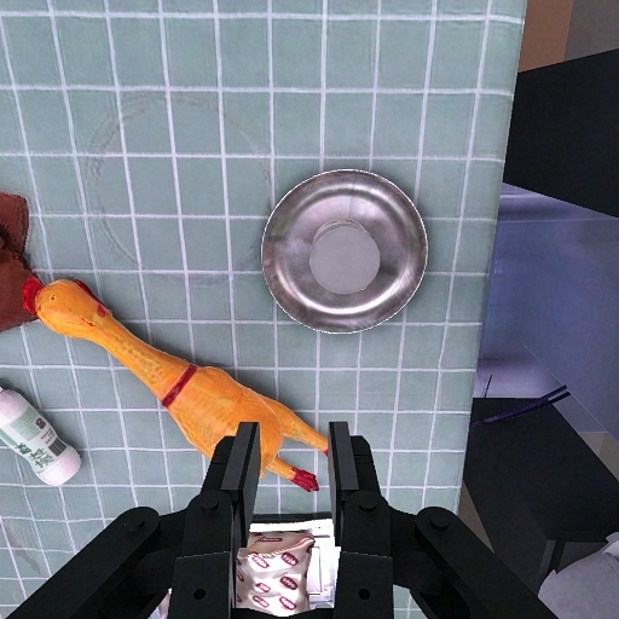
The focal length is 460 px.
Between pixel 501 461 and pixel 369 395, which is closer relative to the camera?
pixel 369 395

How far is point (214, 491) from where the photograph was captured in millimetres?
130

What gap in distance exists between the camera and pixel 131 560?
111 millimetres

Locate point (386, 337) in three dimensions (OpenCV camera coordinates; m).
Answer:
(0.071, 0.026, 0.422)

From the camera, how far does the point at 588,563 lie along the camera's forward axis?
0.50 meters

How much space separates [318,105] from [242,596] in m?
0.51

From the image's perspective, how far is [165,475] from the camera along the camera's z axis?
18.94 inches

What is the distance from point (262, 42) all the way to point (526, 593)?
1.166ft

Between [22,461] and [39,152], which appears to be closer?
[39,152]

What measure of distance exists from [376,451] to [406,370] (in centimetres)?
9.8

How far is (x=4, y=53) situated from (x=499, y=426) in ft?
2.44

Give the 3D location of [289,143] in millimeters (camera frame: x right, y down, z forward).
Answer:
(-16, -130, 358)

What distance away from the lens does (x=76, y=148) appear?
0.36 meters

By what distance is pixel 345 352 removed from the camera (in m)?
0.43

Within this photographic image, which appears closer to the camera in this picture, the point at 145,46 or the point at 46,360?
the point at 145,46

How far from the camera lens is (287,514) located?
1.650 feet

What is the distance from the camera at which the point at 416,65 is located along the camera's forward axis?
339mm
